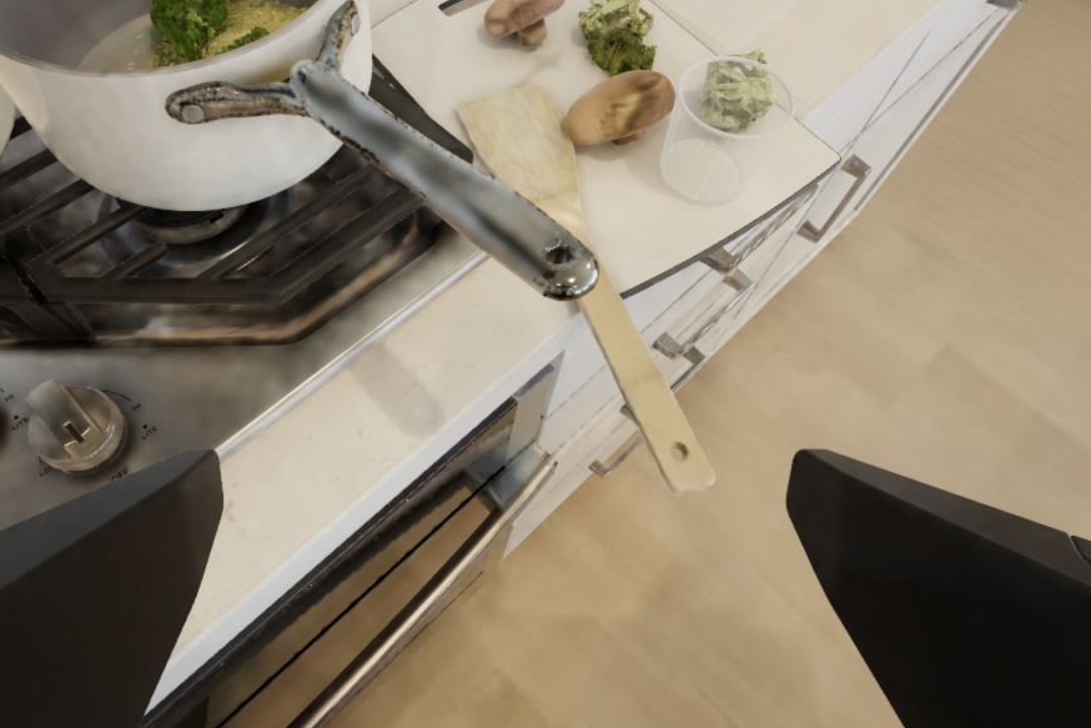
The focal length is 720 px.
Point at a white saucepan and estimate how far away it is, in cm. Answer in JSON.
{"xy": [244, 115], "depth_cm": 32.3}
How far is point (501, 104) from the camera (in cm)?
49.7
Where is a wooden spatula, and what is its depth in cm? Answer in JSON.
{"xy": [534, 127], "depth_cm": 48.8}
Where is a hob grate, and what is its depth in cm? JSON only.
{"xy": [320, 260], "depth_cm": 39.7}
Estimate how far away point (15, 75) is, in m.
0.32
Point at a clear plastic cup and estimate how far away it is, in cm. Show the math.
Pixel: (713, 155)
Edge pixels: (676, 96), (762, 158)
Span in pixels = sqrt((762 - 676)^2 + (158 - 96)^2) = 106 px
Actual span ≈ 6.4 cm
Distance = focal length * actual span / span in pixels = 720 * 6.4 / 106 = 43.5 cm
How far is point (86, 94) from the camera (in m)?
0.31
